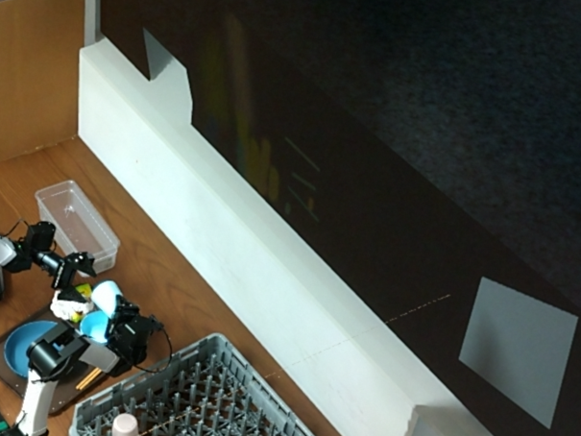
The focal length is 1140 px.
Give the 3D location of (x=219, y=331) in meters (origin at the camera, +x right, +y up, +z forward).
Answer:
(-0.207, -0.331, 3.317)

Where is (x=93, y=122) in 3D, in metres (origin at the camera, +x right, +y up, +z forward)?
(-0.638, 0.310, 3.700)

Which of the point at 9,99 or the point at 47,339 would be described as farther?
the point at 9,99

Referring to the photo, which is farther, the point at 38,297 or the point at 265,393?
the point at 38,297

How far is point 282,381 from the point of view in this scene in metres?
3.220

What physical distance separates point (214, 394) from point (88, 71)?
1.124 metres

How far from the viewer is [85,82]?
11.922 ft

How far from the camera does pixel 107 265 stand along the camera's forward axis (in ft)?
11.178

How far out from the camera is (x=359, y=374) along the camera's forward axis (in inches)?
115.15

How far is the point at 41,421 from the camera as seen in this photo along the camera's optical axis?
2778 mm

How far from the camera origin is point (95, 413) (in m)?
3.036

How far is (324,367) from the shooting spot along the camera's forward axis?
3.061m

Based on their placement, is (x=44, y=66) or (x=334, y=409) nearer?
(x=334, y=409)

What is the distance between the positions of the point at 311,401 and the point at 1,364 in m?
0.861

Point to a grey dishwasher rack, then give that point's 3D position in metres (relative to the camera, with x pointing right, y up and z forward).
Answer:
(211, 349), at (-0.221, -0.368, 3.200)

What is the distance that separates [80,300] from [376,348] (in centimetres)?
83.4

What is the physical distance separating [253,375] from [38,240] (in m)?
0.684

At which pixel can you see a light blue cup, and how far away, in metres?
(104,290), 3.069 metres

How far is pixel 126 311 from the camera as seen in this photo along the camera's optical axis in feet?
9.835
